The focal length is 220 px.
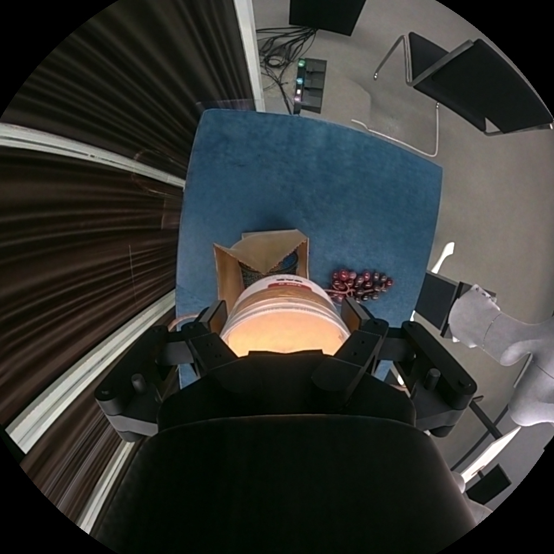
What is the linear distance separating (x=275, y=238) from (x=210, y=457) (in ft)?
0.996

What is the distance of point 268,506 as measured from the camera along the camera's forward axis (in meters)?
0.013

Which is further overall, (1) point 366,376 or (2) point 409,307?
(2) point 409,307

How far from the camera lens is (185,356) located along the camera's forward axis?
10.2 centimetres

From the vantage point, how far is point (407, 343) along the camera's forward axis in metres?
0.094

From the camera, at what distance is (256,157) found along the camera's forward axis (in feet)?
1.341

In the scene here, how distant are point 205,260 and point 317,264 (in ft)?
0.804

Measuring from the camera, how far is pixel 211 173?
1.370 ft

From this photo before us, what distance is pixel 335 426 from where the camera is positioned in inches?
0.96

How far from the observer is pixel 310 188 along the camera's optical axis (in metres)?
0.424

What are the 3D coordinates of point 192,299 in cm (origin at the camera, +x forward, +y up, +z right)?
(48.9, -5.4, -19.8)

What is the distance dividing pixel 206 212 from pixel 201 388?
17.01 inches

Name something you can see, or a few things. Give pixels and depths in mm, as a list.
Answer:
- dark red grapes [344, 275]: 430 mm

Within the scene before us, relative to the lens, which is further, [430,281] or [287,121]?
[430,281]

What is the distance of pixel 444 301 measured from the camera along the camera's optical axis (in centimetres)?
51.3

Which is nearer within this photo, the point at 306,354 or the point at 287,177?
the point at 306,354

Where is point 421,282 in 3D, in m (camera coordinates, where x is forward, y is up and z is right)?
(0.472, -0.014, 0.365)

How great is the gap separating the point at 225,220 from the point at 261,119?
0.236 m
